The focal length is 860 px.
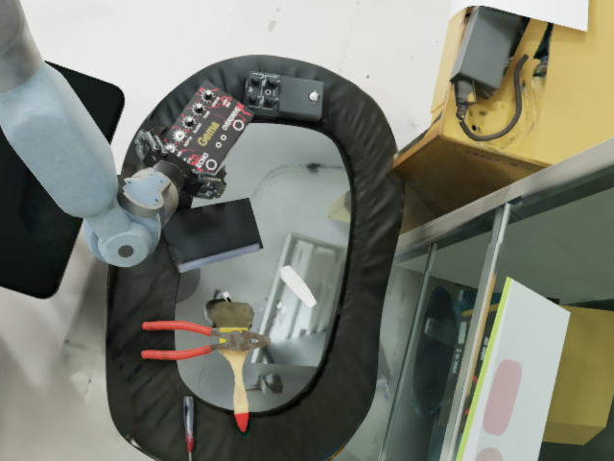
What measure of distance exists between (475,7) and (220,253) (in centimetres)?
52.2

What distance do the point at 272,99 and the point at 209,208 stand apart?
0.199 metres

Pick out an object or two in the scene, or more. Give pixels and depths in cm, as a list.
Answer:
- black rectangular cover (210, 234): 134.0 cm
- paint brush (224, 314): 132.7 cm
- white box (482, 386): 105.5 cm
- power adapter (481, 73): 111.3 cm

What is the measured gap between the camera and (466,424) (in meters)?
1.045

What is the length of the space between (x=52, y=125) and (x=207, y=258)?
466 mm

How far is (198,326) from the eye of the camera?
1.303 metres

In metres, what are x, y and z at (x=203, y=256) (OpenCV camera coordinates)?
(-0.159, 0.041, 1.333)

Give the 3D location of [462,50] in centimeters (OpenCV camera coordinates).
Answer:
(20.2, -23.4, 112.8)

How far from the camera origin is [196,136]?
1.320m

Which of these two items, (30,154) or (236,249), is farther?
(236,249)

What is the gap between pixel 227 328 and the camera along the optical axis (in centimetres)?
132.0

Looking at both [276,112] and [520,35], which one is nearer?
[520,35]

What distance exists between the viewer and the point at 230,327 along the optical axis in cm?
132.6

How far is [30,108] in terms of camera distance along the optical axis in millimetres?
886

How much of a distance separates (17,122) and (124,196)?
17.4cm

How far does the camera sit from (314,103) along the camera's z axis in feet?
4.504

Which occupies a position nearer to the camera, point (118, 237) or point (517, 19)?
point (118, 237)

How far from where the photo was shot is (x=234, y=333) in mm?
1309
